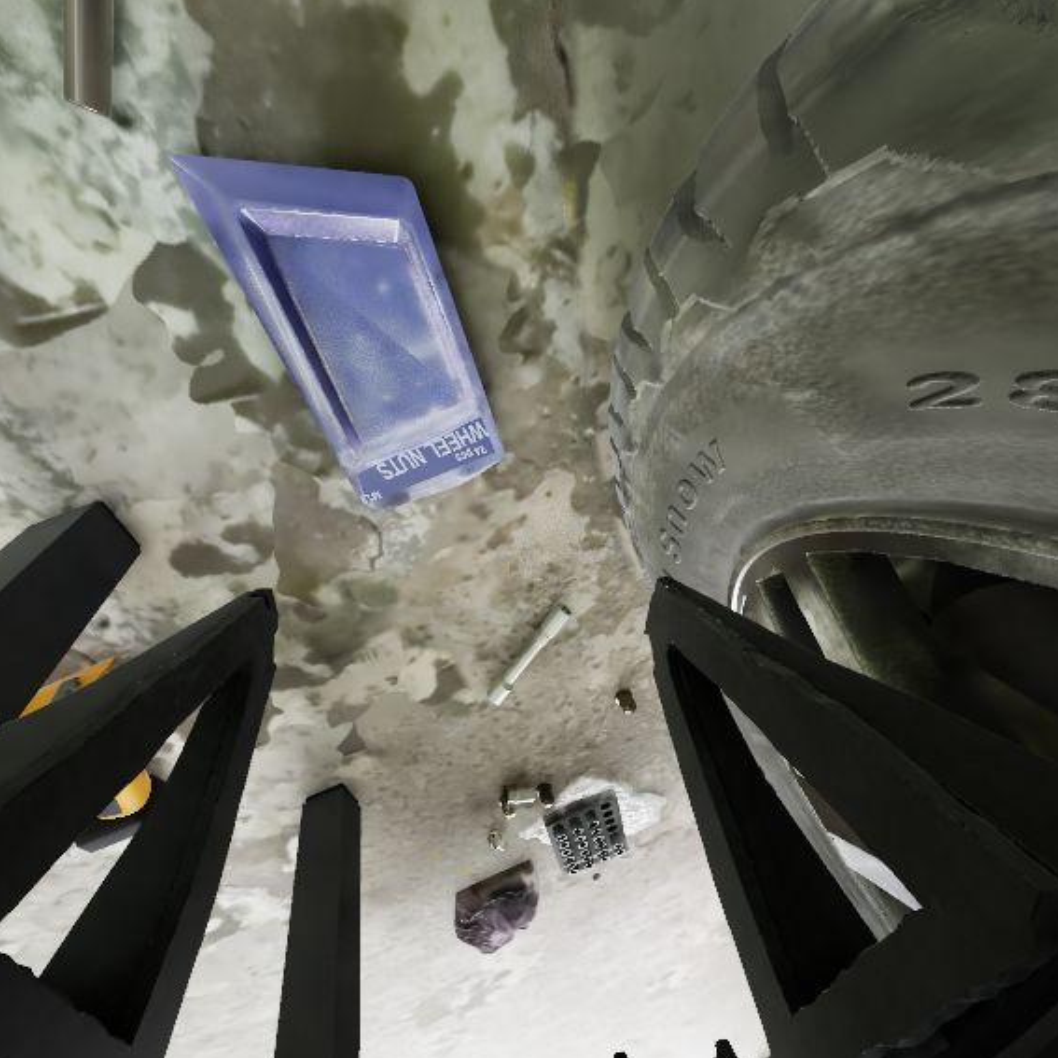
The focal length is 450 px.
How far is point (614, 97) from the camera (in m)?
0.328
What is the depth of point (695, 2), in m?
0.314
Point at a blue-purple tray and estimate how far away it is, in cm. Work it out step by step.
Position in the image: (314, 275)
Edge pixels: (272, 344), (436, 253)
Apparent span = sqrt((436 - 272)^2 + (344 - 253)^2) = 188 px
Actual span ≈ 13.6 cm
Depth = focal length * actual span / apparent span = 450 * 13.6 / 188 = 32.6 cm
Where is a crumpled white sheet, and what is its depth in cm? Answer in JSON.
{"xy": [644, 807], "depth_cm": 76.2}
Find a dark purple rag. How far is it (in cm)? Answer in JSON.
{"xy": [486, 905], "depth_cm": 77.4}
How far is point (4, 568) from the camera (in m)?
0.295
